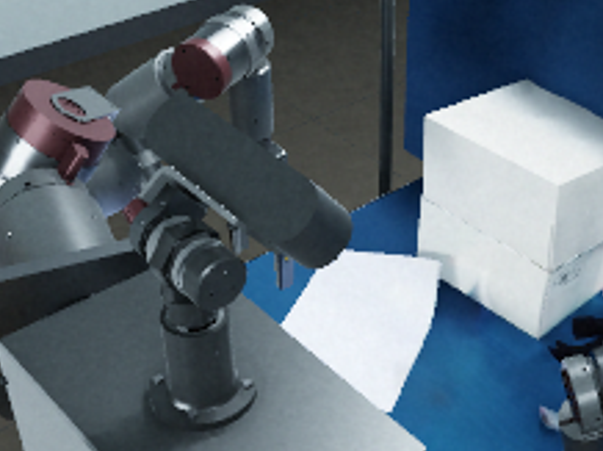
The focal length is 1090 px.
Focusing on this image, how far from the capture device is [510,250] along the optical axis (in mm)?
1533

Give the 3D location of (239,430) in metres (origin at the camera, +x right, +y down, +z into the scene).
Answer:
(-0.040, 0.133, 0.719)

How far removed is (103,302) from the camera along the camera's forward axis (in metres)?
0.83

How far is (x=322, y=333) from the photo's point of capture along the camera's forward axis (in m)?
1.60

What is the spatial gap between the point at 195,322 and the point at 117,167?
2.086 ft

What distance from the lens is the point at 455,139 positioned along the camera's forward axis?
5.089ft

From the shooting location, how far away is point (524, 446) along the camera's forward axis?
4.621ft

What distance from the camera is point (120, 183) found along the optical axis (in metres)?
1.29

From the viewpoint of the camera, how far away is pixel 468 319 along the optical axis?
160.7 cm

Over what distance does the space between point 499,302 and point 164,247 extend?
101.4cm

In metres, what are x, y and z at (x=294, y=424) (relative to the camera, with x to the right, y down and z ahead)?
(-0.004, 0.131, 0.720)

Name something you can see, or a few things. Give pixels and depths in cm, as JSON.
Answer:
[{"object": "white box", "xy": [471, 258], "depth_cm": 160.7}]

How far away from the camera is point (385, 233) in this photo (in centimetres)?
178.4
